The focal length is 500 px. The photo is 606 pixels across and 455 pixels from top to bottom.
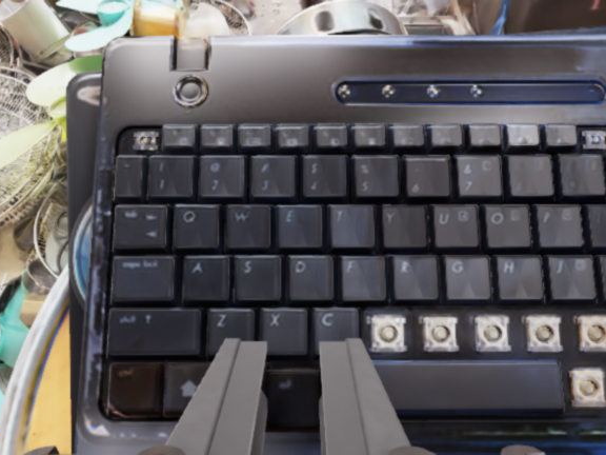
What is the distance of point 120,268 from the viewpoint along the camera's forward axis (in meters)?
0.17

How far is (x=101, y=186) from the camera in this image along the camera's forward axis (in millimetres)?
182

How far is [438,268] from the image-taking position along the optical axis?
0.574 feet

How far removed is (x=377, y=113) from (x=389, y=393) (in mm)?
100

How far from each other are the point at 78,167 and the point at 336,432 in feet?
0.53

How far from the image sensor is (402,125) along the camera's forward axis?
0.594 feet

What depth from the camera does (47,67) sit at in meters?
1.19

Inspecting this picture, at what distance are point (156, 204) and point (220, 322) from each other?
0.163 feet

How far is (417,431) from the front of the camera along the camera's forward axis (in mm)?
167

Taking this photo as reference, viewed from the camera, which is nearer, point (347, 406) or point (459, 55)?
point (347, 406)

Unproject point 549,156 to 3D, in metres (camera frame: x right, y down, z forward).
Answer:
(0.089, -0.026, 0.179)

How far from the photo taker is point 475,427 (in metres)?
0.17

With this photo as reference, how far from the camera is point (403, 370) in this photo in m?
0.17

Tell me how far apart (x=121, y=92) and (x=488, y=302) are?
154 mm

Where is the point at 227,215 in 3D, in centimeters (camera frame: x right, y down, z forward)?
(-2.7, -0.4, 17.7)

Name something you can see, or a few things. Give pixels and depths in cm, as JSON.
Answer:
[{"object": "beige fan blade", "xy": [7, 259], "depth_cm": 83.1}]

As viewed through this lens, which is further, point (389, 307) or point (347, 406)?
point (389, 307)

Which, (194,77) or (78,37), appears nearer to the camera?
(194,77)
